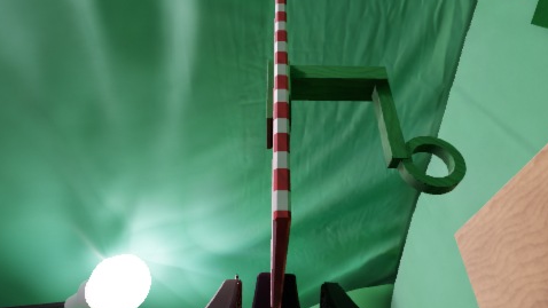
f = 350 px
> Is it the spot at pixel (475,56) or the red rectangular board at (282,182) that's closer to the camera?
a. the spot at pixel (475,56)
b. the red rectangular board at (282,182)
b. the red rectangular board at (282,182)
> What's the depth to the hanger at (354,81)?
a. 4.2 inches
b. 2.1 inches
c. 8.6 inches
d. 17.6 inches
c. 8.6 inches
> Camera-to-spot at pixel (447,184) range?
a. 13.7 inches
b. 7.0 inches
b. 7.0 inches
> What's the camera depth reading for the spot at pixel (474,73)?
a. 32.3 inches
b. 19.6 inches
b. 19.6 inches
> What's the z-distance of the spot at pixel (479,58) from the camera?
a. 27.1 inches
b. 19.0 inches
b. 19.0 inches
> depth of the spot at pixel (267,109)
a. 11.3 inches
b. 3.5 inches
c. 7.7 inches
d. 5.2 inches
c. 7.7 inches
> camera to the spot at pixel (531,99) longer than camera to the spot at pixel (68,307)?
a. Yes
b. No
b. No
